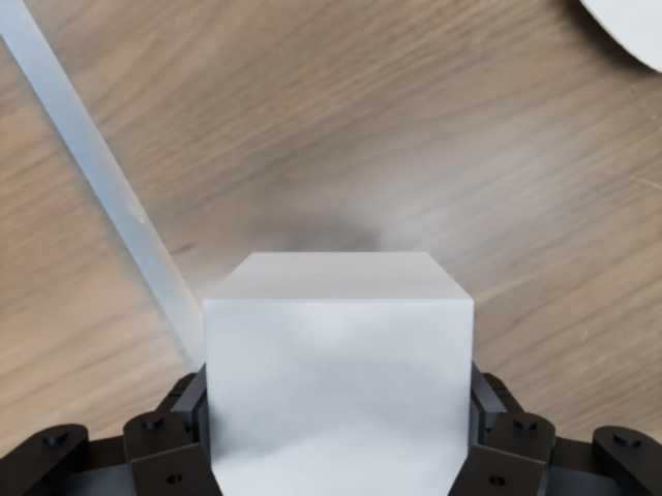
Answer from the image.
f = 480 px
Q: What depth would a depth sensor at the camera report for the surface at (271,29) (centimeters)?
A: 21.0
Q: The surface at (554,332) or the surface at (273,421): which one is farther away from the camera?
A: surface at (554,332)
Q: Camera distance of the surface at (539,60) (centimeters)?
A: 21.0
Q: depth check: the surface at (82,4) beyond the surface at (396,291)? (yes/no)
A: Yes
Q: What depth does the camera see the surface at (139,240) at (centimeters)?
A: 22.7
